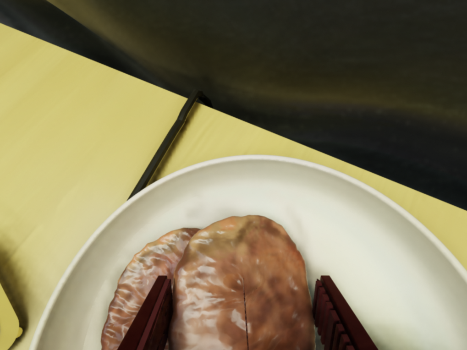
lateral correction for the black power cord ... Left.
the black power cord forward separation from the jaw tips along the tool axis ... 10.6 cm.
wrist image vertical delta from the tool axis to the black power cord ... 8.4 cm up.
